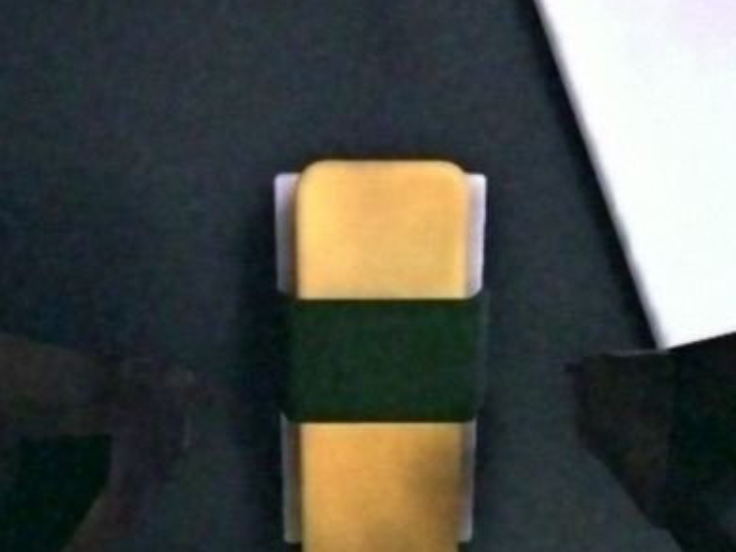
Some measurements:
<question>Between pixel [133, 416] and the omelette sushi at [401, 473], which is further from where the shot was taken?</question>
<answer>the omelette sushi at [401, 473]</answer>
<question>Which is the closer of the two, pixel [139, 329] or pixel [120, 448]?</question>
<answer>pixel [120, 448]</answer>
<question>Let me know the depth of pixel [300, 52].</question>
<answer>roughly 133 mm</answer>
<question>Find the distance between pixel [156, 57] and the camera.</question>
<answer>roughly 132 mm</answer>
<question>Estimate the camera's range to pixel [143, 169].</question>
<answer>roughly 136 mm</answer>
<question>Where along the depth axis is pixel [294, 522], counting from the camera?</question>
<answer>roughly 126 mm</answer>
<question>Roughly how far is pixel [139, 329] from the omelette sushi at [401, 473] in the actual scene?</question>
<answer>roughly 64 mm</answer>
